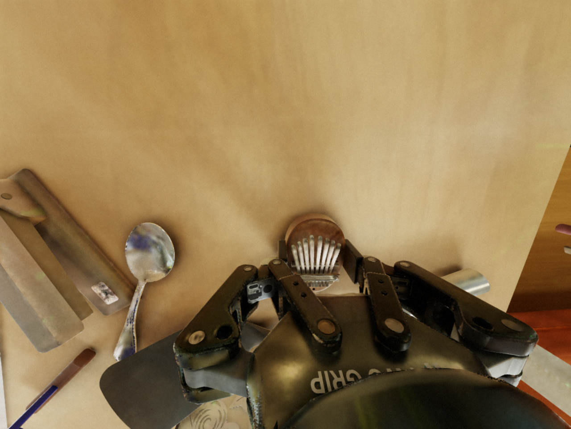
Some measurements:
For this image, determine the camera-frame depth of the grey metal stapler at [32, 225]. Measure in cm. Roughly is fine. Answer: 14 centimeters.
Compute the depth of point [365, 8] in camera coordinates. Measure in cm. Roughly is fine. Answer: 12 centimeters.
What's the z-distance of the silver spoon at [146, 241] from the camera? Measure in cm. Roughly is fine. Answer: 16 centimeters.
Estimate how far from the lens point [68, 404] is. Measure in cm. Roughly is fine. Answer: 22 centimeters.
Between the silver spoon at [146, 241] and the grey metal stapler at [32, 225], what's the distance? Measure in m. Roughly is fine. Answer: 0.08 meters.
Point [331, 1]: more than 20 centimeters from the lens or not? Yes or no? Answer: No.
